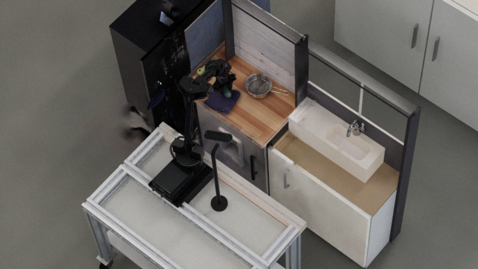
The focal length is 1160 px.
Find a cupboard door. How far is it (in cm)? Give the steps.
Position in the image: (347, 222)
Endpoints: (268, 171), (368, 242)
Span in pixels = √((368 - 268)² + (242 - 171)²) = 123 px
Physical span ≈ 46.4 cm
Depth = focal length · physical span / span in pixels = 1160 · 46.4 / 123 = 437.6 cm
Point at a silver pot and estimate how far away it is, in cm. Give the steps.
Position in the image: (255, 81)
Endpoints: (265, 74), (267, 94)
Span in pixels = √((267 - 265)² + (94 - 74)²) = 20 px
Physical span ≈ 7.7 cm
Depth = focal length · physical span / span in pixels = 1160 · 7.7 / 20 = 446.6 cm
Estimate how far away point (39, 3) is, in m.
5.157
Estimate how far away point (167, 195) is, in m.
3.995
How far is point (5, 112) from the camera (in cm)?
487.0
